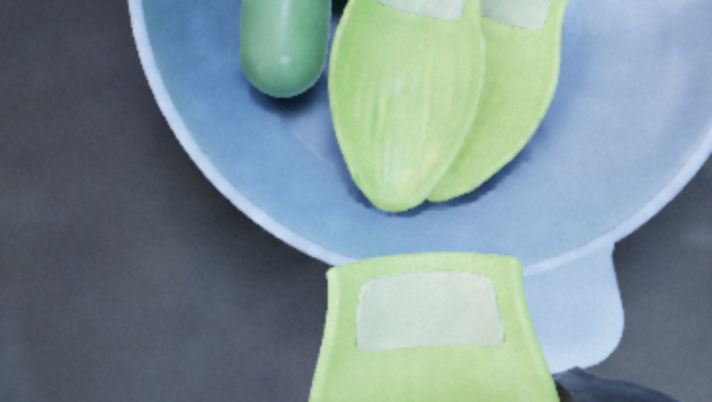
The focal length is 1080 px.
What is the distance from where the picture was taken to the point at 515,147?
0.240 meters

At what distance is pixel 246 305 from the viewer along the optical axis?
24.8cm

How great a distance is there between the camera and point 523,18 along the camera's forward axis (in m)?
0.243

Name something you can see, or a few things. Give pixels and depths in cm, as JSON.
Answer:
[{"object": "green capsule", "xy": [301, 18], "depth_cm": 23.2}, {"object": "green leaf", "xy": [416, 127], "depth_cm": 24.0}]

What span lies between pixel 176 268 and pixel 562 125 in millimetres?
95

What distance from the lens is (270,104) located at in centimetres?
24.8

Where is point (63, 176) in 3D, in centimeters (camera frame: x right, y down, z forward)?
(-6.8, -0.6, 24.9)

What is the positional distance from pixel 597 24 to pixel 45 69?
0.129m

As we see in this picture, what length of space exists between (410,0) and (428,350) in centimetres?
10.9

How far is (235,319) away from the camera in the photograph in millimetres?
248

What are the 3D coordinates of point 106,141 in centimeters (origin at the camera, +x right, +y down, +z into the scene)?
(-5.8, -1.4, 25.0)

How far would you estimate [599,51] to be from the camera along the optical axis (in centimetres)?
25.0

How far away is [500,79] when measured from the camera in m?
0.247

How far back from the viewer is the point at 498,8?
0.805ft
